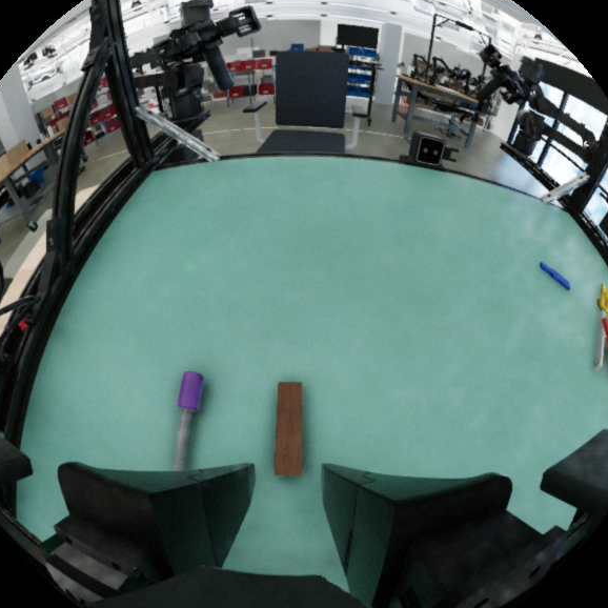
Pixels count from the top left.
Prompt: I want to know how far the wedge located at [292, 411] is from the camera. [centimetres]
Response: 13.2

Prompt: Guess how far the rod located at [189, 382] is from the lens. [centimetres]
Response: 13.1

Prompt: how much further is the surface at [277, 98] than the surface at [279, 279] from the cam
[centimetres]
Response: 109.9

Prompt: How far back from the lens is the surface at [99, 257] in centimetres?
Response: 20.9

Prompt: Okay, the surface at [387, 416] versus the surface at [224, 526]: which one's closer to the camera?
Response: surface at [224, 526]

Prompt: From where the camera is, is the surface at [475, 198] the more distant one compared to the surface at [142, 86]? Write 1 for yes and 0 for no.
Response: 0

